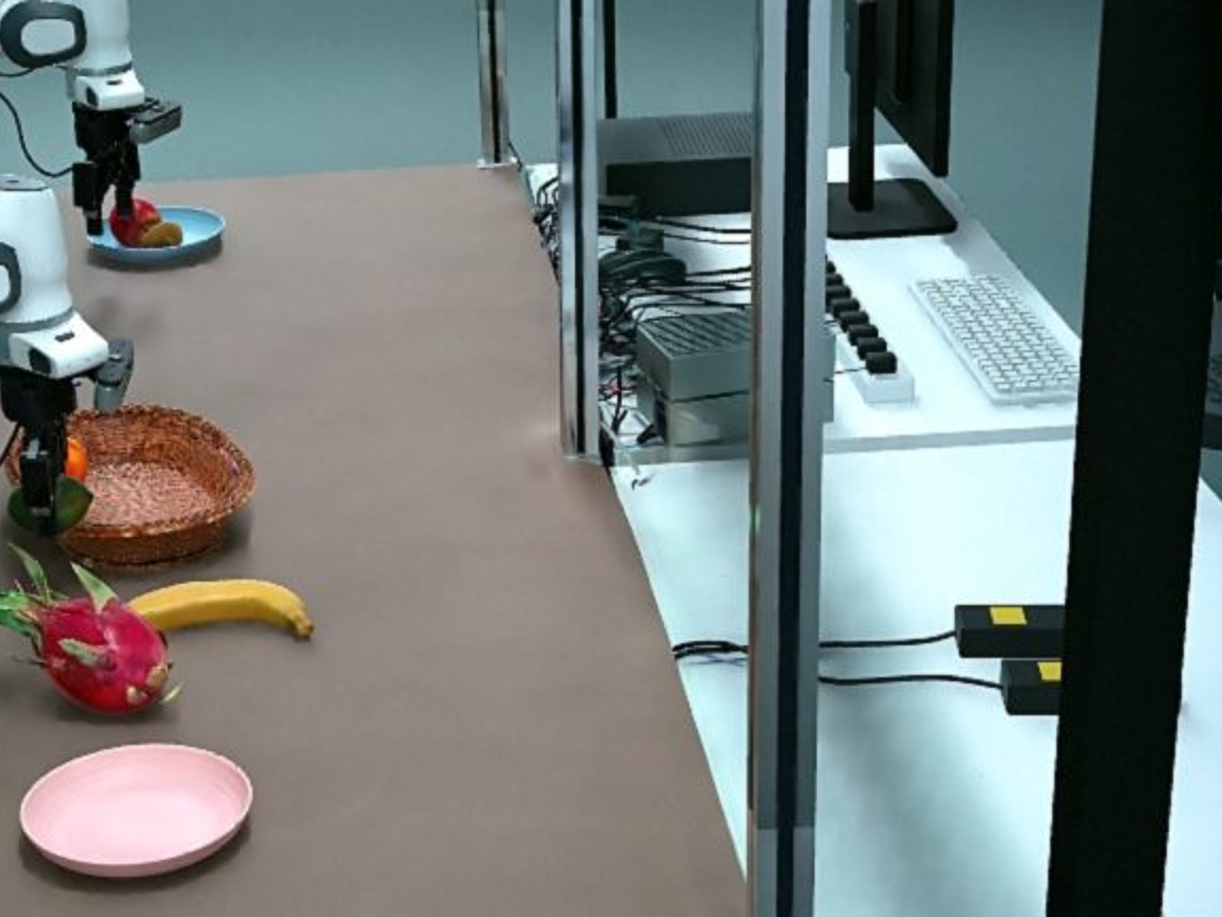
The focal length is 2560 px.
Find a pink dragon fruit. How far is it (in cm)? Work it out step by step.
Pixel: (113, 652)
Endpoints: (39, 664), (99, 579)
Size in pixels = √((99 - 39)² + (664 - 579)²) = 104 px
True size ≈ 9.6 cm
Distance = focal length × true size / size in pixels = 2560 × 9.6 / 104 = 236.3 cm
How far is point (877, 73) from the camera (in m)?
3.584
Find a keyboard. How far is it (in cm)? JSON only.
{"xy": [989, 340], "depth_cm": 316.8}
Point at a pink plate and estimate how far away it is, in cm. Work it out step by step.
Pixel: (198, 794)
Endpoints: (19, 810), (247, 810)
Size in pixels = 247 - 19 = 228 px
True size ≈ 19.5 cm
Distance = focal length × true size / size in pixels = 2560 × 19.5 / 228 = 218.9 cm
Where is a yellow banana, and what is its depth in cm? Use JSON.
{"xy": [253, 595], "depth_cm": 255.0}
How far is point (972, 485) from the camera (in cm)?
281.4
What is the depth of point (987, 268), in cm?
346.9
